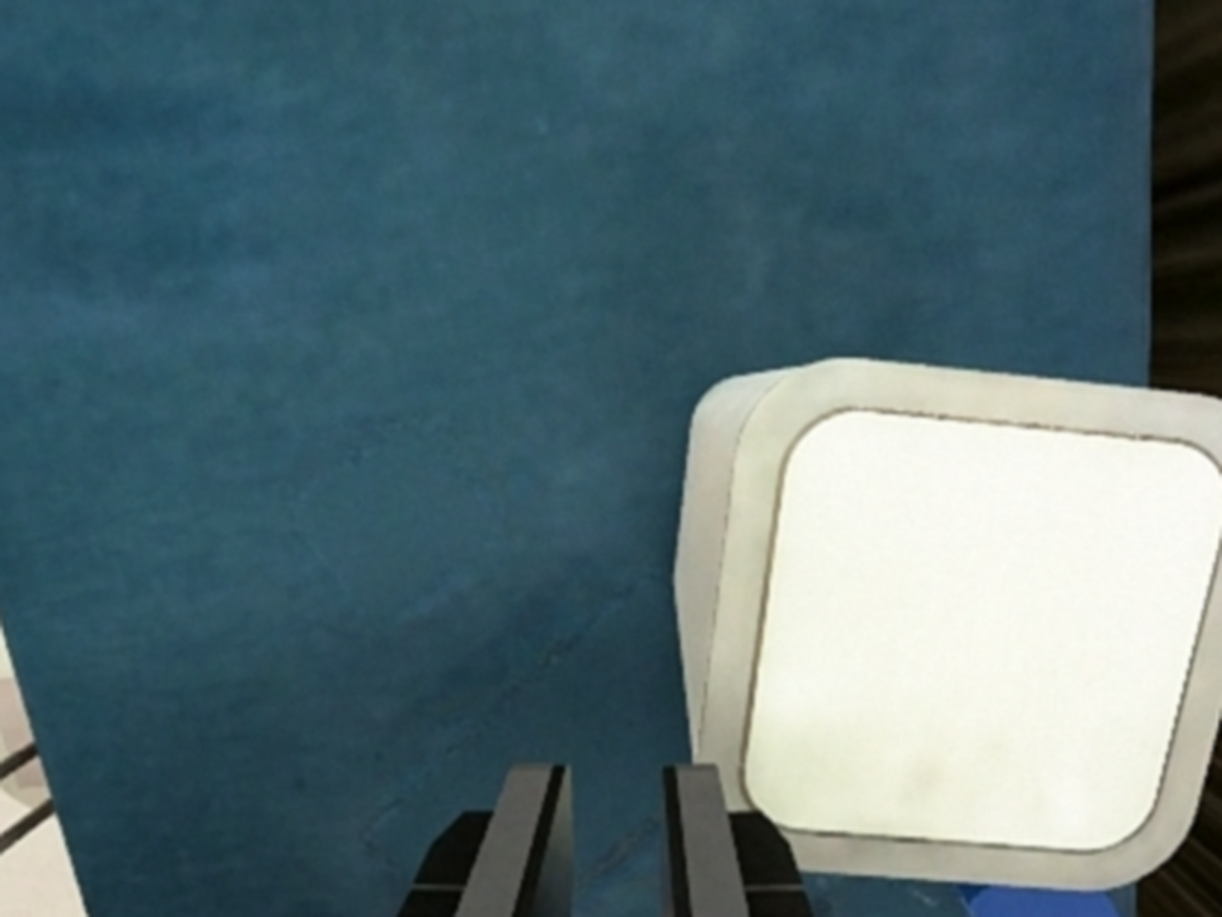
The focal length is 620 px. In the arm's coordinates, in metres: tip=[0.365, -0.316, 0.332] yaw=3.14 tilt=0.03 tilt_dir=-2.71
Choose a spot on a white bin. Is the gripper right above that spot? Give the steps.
White bin: at (889, 658)
Where the gripper would land: (627, 481)
Offset right in the picture: about 0.069 m
Offset up in the picture: about -0.017 m
Picture right, in the arm's axes = (cos(yaw), sin(yaw)) = (cos(3.14), sin(3.14)) = (-1.000, 0.002)
Picture up, in the arm's axes = (-sin(yaw), cos(yaw)) = (-0.002, -1.000)
Move = offset right * picture right + offset up * picture up = 0.069 * (-1.000, 0.002) + (-0.017) * (-0.002, -1.000) = (-0.069, 0.017) m
Target = tip + move = (0.365, -0.316) + (-0.069, 0.017) = (0.296, -0.299) m
Length of the move = sqrt((-0.069)^2 + 0.017^2) = 0.071 m
Lined up (within 0.02 m)? 0.071 >= 0.02, so no
